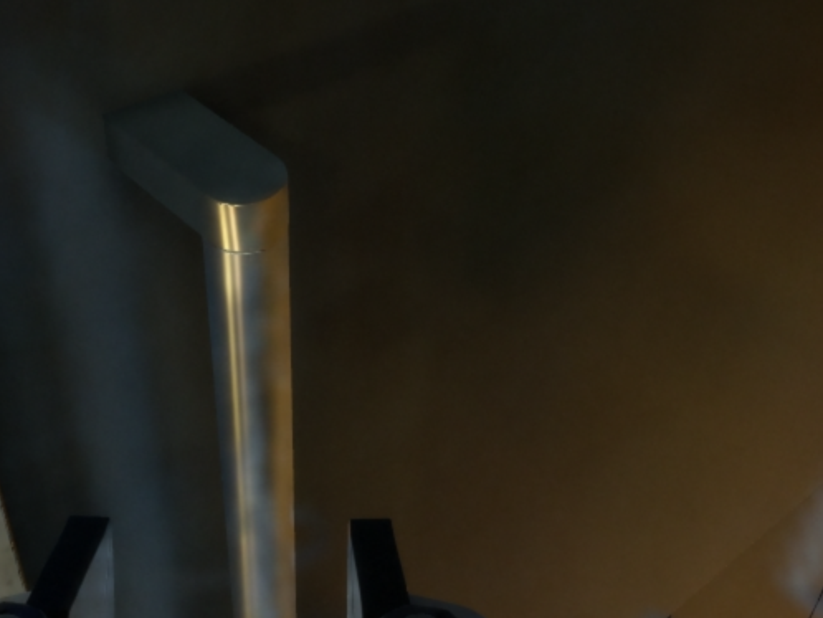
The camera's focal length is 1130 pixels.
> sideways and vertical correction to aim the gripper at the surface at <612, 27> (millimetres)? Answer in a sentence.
The end effector points straight at the surface at <612, 27> after shifting 82 millimetres right and 92 millimetres up.
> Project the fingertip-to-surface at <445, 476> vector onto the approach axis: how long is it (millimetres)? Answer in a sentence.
In the gripper's forward direction, the gap from the tips to the surface at <445, 476> measures 117 millimetres.
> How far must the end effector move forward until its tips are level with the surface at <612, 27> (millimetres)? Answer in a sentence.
The remaining forward travel before the fingers are even with the surface at <612, 27> is 85 millimetres.
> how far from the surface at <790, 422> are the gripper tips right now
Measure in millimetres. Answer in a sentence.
The distance from the fingertips to the surface at <790, 422> is 393 millimetres.
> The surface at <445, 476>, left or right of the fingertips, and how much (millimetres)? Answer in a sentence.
To be in line with the surface at <445, 476>, the fingertips should slide 53 millimetres right.
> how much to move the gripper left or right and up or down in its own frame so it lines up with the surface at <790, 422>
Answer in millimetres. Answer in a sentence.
In the gripper's own frame, pointing the fingers straight at the surface at <790, 422> calls for a shift of 235 millimetres right and 74 millimetres down.
